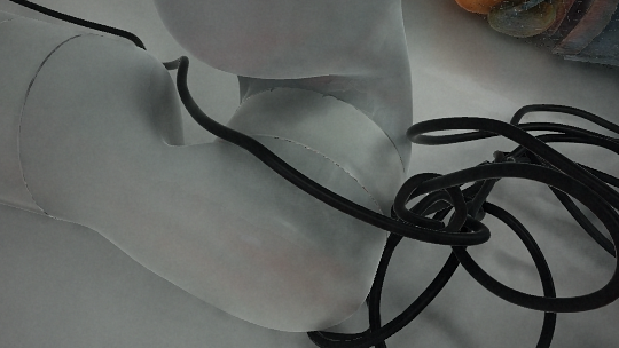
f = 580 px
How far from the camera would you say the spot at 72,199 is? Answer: ~206mm
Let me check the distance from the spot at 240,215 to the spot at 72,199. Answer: ~75mm
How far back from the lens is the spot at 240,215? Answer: ~166mm
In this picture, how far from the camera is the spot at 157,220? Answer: ~179mm
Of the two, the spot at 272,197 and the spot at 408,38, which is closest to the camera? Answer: the spot at 272,197
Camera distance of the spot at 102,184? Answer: ~189mm
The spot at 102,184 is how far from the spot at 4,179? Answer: ~47mm
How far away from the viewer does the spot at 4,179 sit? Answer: ~210mm
